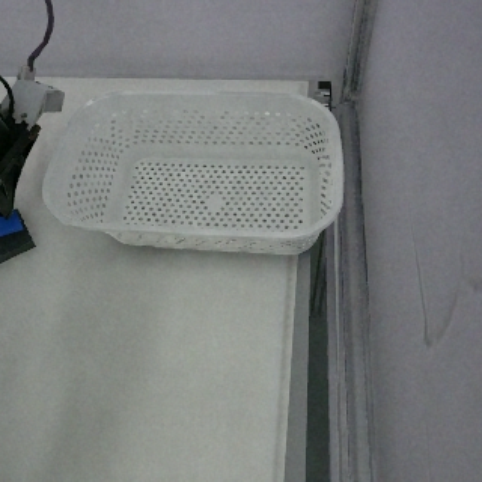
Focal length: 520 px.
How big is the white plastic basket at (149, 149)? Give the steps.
Real size ≈ 35.1 cm
Opposite edges: (48, 167), (343, 175)
Size in pixels = √((343 − 48)² + (175 − 167)²) = 295 px
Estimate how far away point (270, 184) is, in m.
0.71
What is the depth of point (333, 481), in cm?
52.9
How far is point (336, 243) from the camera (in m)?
0.71
